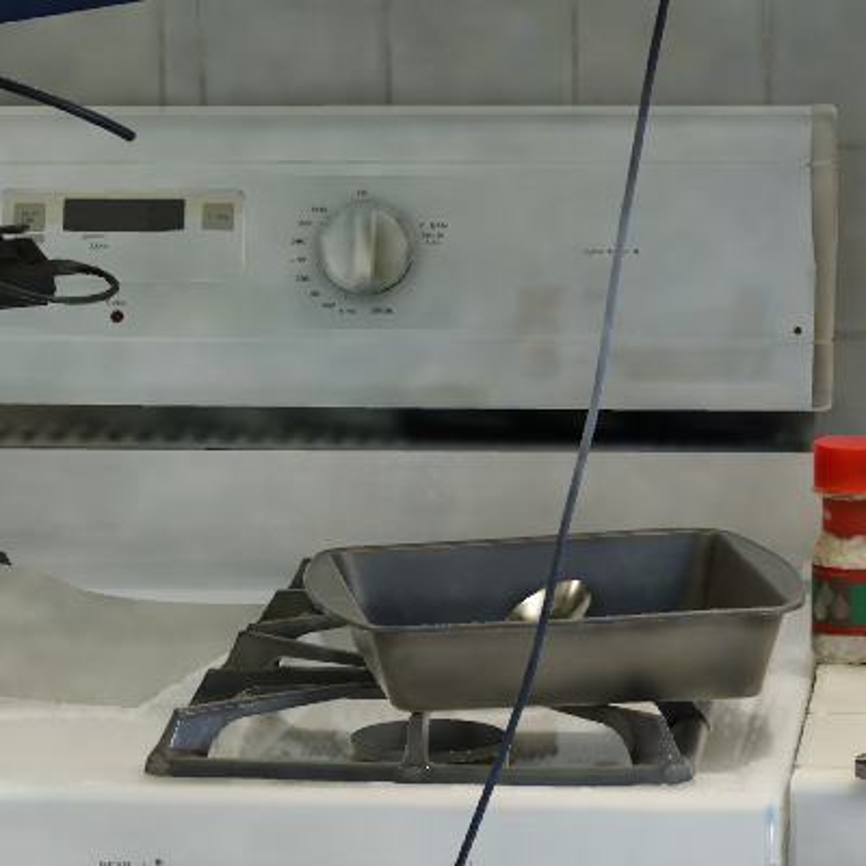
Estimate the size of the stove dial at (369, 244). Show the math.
Actual size ~ 5.2 cm
Edge pixels: (333, 281), (398, 216)
Size in the image = sqrt((398 - 333)**2 + (281 - 216)**2) = 92 px
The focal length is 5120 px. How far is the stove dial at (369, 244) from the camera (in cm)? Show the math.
Depth = focal length * actual size / size in the image = 5120 * 5.2 / 92 = 289.4 cm
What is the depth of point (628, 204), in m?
1.910
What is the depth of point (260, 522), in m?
2.983
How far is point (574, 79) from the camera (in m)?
2.991
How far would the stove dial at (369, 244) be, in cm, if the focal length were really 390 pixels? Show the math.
Depth = focal length * actual size / size in the image = 390 * 5.2 / 92 = 22.0 cm
